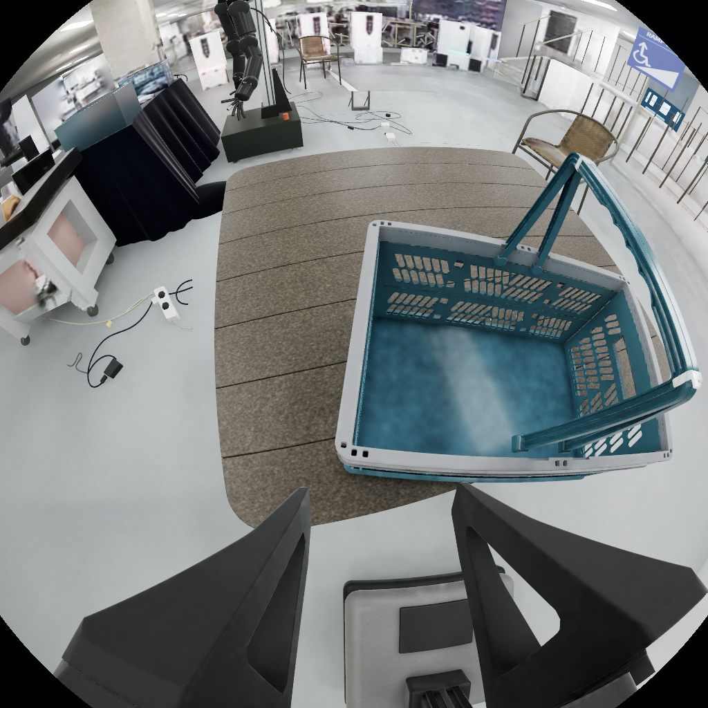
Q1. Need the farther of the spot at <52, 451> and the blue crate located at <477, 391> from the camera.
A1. The spot at <52, 451>

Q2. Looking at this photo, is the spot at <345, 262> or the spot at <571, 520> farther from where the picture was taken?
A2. The spot at <571, 520>

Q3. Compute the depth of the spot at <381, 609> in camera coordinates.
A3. 56.7 cm

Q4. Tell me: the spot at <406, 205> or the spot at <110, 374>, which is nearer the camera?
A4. The spot at <406, 205>

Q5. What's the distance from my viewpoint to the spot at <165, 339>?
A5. 113.1 cm

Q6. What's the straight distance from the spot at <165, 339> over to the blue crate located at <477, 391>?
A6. 124.9 cm

